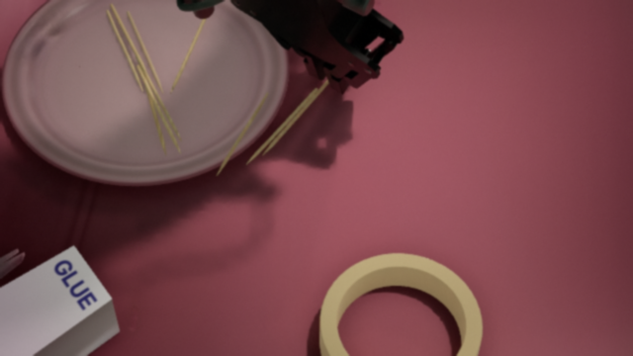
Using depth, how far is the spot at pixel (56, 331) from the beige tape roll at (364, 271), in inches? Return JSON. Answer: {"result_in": 5.8}
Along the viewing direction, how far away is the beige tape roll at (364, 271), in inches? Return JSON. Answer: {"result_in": 23.1}
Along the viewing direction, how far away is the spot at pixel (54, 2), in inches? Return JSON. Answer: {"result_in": 27.6}
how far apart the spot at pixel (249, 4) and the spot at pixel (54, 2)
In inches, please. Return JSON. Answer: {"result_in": 5.6}
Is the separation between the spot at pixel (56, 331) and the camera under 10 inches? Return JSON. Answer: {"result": false}
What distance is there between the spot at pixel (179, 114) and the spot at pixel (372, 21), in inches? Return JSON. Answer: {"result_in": 4.9}
